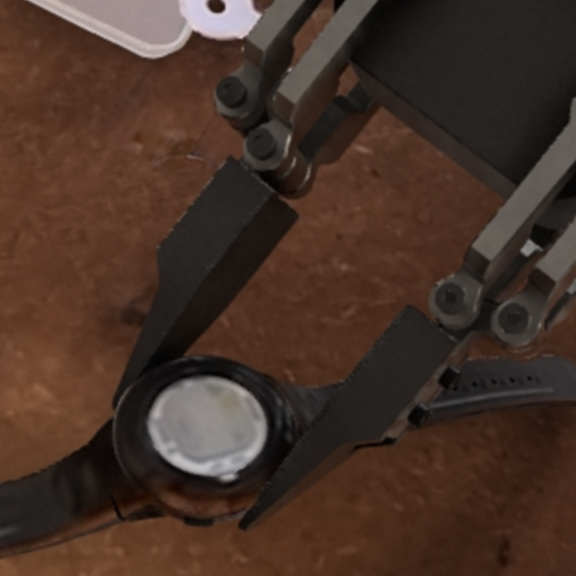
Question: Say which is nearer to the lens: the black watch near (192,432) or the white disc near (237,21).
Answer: the black watch

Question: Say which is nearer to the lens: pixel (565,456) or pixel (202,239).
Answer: pixel (202,239)

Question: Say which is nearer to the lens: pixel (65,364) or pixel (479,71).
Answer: pixel (479,71)

